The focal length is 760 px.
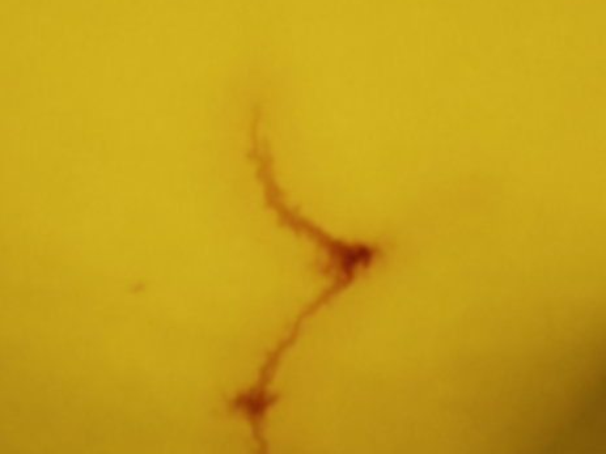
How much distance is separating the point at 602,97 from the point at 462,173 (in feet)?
0.06

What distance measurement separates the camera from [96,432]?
8.0 cm

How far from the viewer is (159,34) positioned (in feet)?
0.26

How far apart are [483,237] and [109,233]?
40 mm

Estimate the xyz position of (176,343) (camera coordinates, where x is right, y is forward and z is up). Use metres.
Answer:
(-0.013, 0.081, -0.012)

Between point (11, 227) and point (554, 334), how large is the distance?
6.0 cm

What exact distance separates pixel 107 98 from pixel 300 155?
2.0cm

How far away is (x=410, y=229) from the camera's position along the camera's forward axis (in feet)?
0.27

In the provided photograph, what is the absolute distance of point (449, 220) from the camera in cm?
8.3

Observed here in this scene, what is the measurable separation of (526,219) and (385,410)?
2.6cm

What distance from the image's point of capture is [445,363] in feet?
0.28

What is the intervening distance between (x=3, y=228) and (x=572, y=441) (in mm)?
67

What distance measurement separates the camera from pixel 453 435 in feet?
0.28

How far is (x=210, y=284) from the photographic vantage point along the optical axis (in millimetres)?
81

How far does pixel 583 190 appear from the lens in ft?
0.28

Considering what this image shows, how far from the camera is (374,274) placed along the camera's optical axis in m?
0.08

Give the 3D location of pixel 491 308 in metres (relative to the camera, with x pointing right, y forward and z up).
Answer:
(0.021, 0.085, -0.009)

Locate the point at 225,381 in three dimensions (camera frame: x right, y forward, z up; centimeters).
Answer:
(-0.8, 8.2, -1.7)
